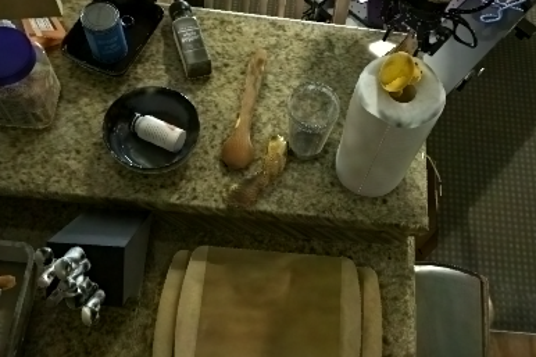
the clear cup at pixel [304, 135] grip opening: 4 inches
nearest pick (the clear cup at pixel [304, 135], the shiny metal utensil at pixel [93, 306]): the shiny metal utensil
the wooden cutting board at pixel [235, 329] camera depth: 47 inches
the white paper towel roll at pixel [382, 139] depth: 41 inches
